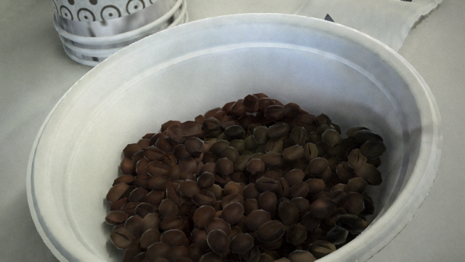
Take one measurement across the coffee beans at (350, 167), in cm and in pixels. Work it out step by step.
Physical size ≈ 2.8 cm
Edge pixels: (307, 167), (377, 167)
Size in the image = 377 - 307 = 70 px
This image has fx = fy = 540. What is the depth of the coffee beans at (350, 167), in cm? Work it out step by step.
Depth = focal length · physical size / size in the image = 540 · 2.8 / 70 = 21.6 cm
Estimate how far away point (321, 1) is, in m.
0.361
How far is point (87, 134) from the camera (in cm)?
23.3
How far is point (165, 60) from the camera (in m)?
0.260
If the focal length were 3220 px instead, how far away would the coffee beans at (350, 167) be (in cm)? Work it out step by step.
Depth = focal length · physical size / size in the image = 3220 · 2.8 / 70 = 128.8 cm
